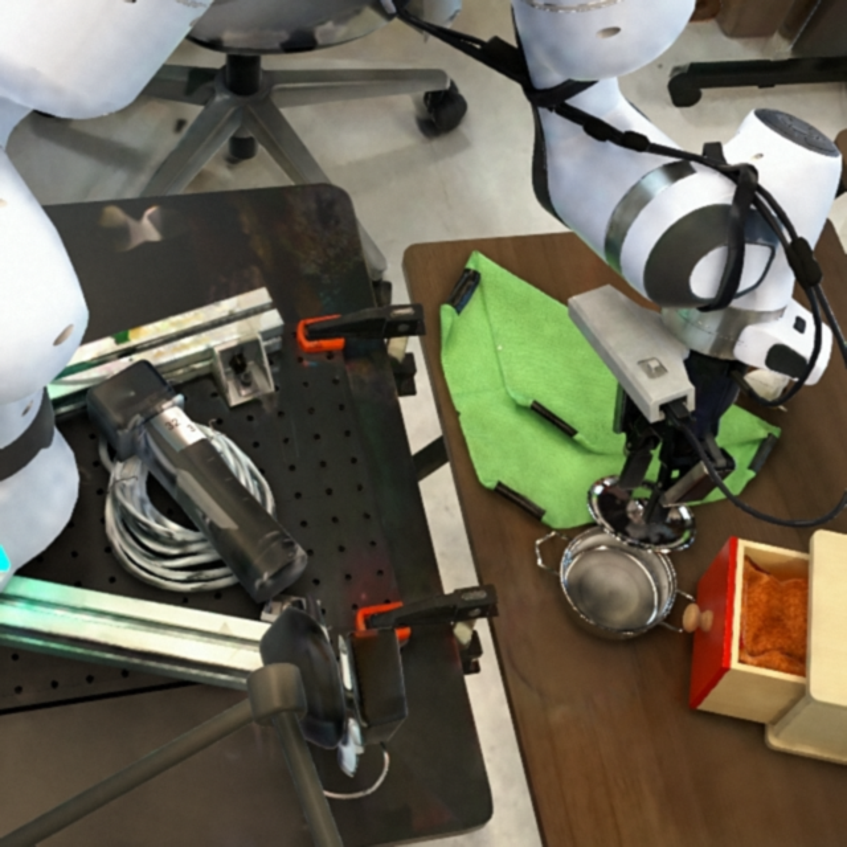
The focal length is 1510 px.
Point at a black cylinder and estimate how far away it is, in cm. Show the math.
Position in the image: (164, 430)
Edge pixels: (108, 378), (229, 584)
Size in the image = √((229 - 108)² + (584 - 378)²) = 239 px
Actual size ≈ 18.2 cm
Depth = focal length · actual size / size in the image = 1510 · 18.2 / 239 = 115.0 cm
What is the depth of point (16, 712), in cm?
108.1
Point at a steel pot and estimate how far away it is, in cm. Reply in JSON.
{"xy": [606, 584], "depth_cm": 127.7}
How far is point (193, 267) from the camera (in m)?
1.305
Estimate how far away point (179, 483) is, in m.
1.118
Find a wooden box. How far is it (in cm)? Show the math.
Position in the image: (749, 691)
Edge pixels: (764, 545), (764, 743)
Size in the image = 743 - 545 = 198 px
Actual size ≈ 16.3 cm
Depth = focal length · actual size / size in the image = 1510 · 16.3 / 198 = 124.3 cm
